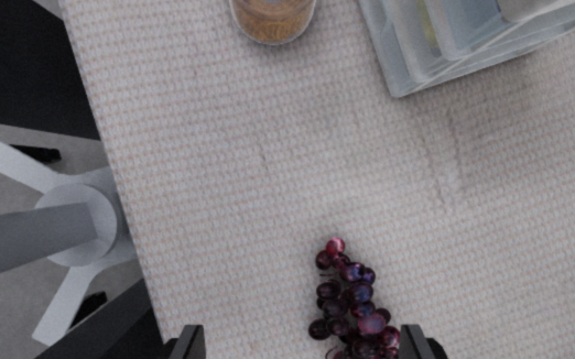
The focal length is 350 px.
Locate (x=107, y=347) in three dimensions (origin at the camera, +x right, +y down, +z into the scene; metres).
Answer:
(-0.234, 0.219, 0.470)

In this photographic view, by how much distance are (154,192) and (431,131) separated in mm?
299

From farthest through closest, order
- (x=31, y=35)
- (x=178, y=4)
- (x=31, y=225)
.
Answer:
(x=31, y=225), (x=31, y=35), (x=178, y=4)

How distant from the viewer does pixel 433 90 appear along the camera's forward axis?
0.370m

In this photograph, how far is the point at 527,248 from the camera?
1.229 ft

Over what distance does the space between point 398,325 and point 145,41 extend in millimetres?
400

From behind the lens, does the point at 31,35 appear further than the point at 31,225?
No

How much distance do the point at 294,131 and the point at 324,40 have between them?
101 millimetres

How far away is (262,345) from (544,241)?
32.7cm

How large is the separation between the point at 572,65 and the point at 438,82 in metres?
0.154

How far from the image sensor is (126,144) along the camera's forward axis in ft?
1.216

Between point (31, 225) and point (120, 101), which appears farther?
point (31, 225)

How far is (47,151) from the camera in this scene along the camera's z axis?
104.2cm

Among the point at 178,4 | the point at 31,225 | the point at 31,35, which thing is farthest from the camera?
the point at 31,225

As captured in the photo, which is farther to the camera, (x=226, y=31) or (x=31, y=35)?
(x=31, y=35)

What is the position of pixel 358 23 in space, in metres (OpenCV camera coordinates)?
(0.076, -0.165, 0.369)

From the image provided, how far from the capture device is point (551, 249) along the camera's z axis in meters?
0.375

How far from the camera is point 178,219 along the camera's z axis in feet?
1.222

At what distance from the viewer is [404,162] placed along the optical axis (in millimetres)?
372

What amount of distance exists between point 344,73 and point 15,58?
1.345 feet

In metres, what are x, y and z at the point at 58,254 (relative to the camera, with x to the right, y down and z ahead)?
(-0.461, 0.152, 0.734)

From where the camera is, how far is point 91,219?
728 mm

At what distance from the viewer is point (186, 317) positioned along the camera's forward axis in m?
0.375
